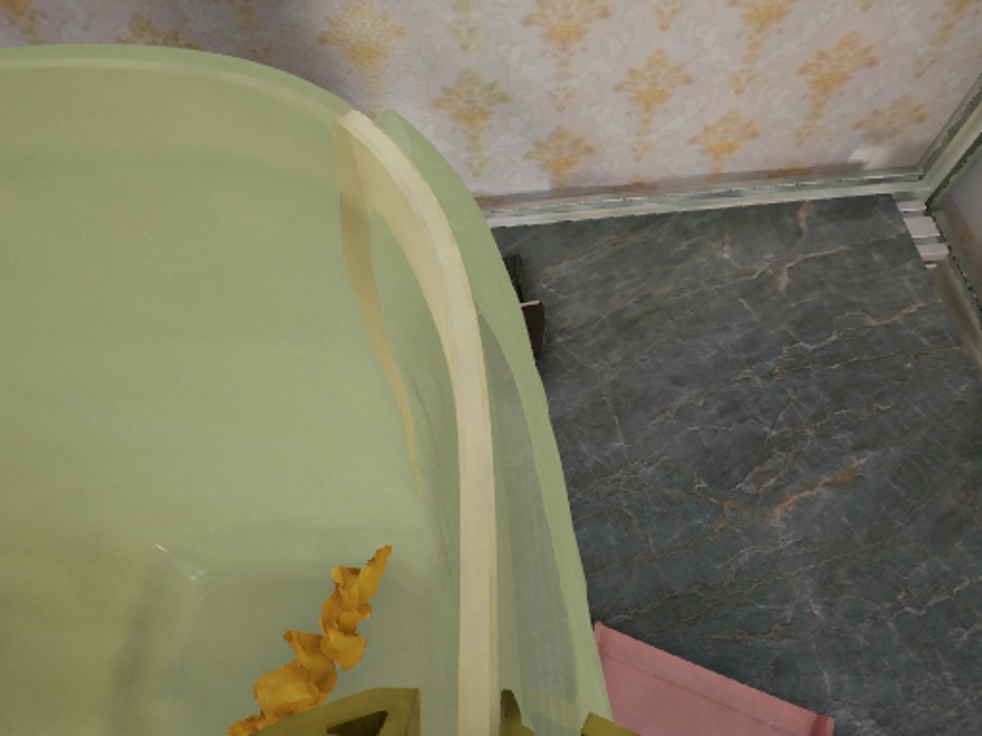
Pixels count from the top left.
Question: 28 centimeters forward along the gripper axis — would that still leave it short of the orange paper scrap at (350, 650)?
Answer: no

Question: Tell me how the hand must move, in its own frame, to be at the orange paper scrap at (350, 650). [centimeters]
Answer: Go 6.7 centimeters to the left, 16.3 centimeters down and 20.2 centimeters forward.

